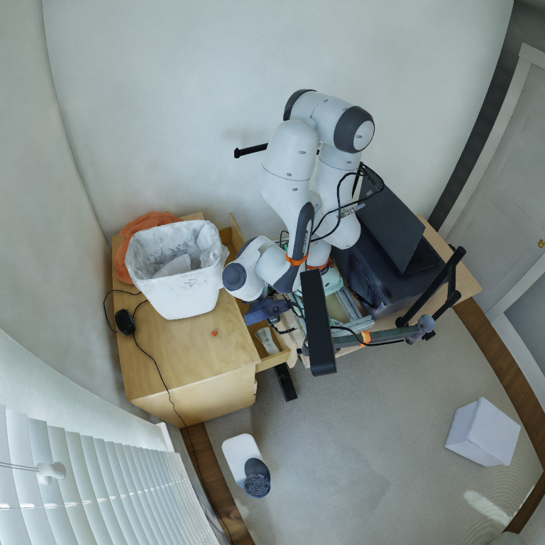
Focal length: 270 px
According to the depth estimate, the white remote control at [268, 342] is 110 cm from the camera.
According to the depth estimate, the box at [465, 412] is 129 cm from the camera.
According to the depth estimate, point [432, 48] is 97 cm from the camera.
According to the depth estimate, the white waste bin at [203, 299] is 83 cm from the camera.
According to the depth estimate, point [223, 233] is 141 cm from the camera.
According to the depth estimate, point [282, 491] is 112 cm from the camera.
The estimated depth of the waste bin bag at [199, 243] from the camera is 84 cm.
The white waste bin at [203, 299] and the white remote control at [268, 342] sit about 39 cm from each other.
